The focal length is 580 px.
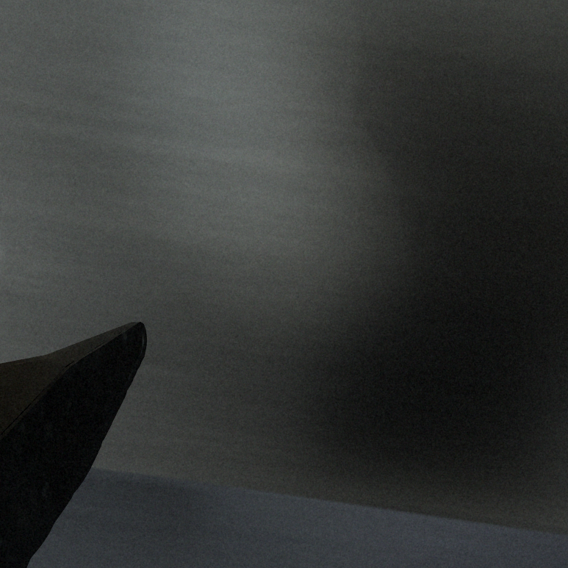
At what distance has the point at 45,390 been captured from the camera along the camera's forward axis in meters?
0.087

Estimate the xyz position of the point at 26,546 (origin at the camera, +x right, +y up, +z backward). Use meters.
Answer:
(-0.035, -0.036, -0.081)

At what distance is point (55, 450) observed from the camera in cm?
8.9

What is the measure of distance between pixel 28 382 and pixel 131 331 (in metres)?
0.032

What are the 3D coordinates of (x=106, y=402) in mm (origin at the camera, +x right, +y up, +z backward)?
(-32, -22, -108)

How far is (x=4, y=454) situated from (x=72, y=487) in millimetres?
22

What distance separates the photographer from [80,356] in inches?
3.93

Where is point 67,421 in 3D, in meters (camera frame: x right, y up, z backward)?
(-0.034, -0.022, -0.093)

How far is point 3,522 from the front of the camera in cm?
7.6

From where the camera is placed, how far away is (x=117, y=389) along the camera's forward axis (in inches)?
4.46

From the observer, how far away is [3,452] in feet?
0.249

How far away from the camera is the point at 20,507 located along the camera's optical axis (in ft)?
0.262

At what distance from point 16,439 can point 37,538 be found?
0.017 m

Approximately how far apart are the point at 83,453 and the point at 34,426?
18 millimetres

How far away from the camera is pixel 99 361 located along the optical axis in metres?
0.105

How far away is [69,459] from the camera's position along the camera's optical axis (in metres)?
0.094

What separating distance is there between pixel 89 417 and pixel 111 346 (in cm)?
1.5
